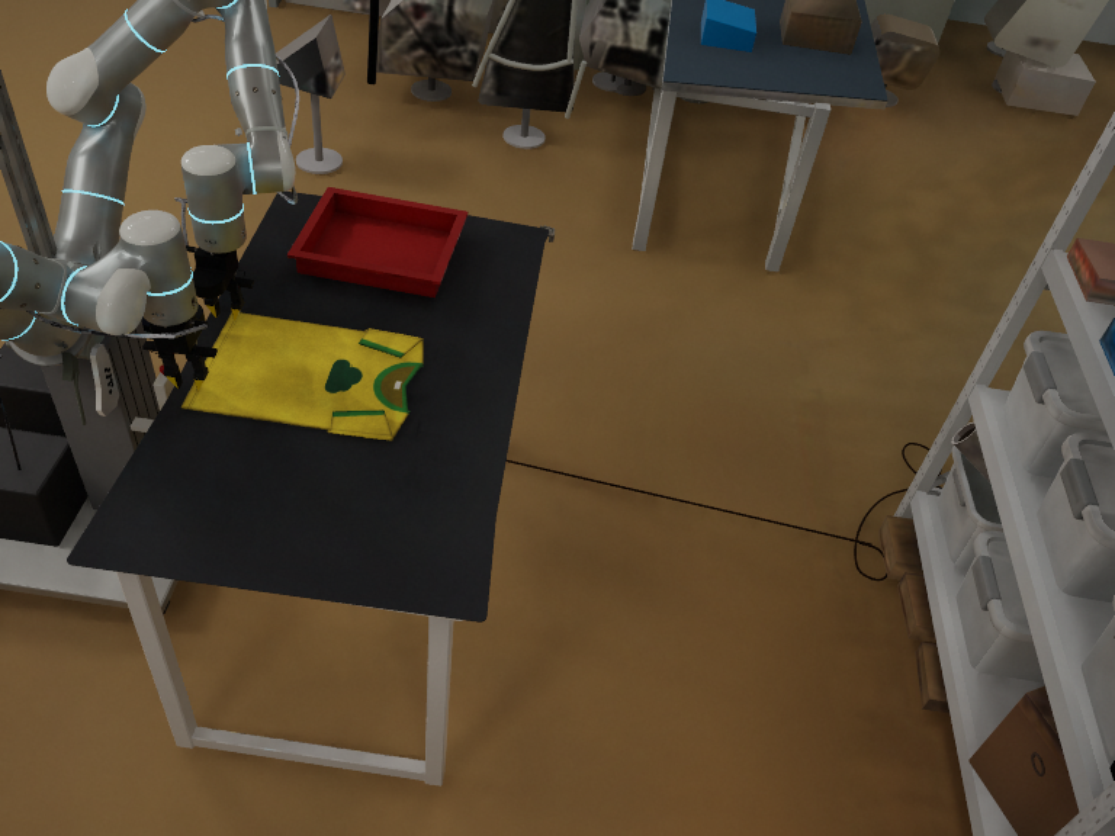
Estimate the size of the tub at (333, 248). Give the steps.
Real size ≈ 34.8 cm
Edge pixels: (303, 227), (451, 254)
Size in pixels = √((451 - 303)² + (254 - 227)²) = 150 px
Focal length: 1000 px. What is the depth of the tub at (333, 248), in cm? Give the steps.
Depth = focal length × real size / size in pixels = 1000 × 34.8 / 150 = 232.0 cm
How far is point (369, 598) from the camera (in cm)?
168.4
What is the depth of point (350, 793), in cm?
220.3
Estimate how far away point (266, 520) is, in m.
1.777
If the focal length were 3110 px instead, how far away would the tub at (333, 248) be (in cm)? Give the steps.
Depth = focal length × real size / size in pixels = 3110 × 34.8 / 150 = 721.5 cm
